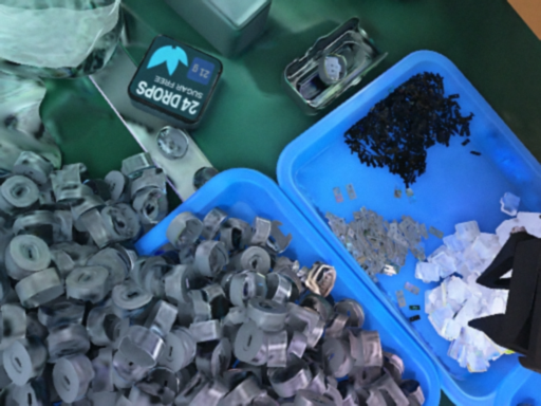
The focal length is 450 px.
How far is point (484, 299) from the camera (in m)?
0.40
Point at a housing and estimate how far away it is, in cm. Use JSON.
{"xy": [142, 337], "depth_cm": 28.4}
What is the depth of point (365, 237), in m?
0.41
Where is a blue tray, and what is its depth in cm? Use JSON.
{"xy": [311, 161], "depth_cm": 41.9}
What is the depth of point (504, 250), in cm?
31.8
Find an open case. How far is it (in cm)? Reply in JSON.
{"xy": [366, 55], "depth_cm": 44.8}
